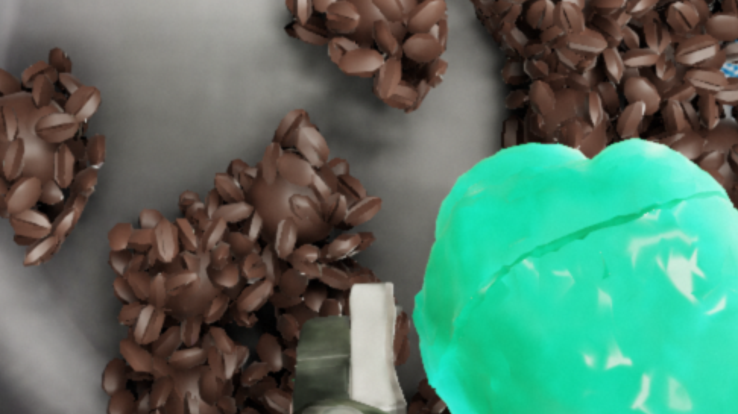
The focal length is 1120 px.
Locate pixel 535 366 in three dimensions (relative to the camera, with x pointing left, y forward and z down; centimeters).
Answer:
(-2.1, 14.3, 2.0)

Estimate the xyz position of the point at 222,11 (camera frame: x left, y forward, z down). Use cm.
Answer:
(3.4, 25.9, -4.5)

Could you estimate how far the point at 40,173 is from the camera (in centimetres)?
24.2

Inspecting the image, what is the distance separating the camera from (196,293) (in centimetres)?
24.6

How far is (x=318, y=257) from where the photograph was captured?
0.805 ft

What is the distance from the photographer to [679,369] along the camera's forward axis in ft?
0.46

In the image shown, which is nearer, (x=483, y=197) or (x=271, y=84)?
(x=483, y=197)

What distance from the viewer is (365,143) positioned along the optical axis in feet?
0.88

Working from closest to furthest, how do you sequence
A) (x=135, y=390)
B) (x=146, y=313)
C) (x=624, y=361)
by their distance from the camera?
(x=624, y=361) < (x=146, y=313) < (x=135, y=390)

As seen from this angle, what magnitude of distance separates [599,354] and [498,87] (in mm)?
135

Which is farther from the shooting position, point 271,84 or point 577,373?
point 271,84

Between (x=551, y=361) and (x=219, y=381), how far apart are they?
0.12m

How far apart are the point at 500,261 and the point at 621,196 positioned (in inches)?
0.71

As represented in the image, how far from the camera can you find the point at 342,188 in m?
0.25

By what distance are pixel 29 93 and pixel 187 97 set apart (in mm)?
36

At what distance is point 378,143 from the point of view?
267 millimetres

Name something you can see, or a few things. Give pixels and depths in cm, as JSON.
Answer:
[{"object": "green toy vegetable", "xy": [588, 323], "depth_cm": 14.0}]

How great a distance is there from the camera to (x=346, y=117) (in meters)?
0.27
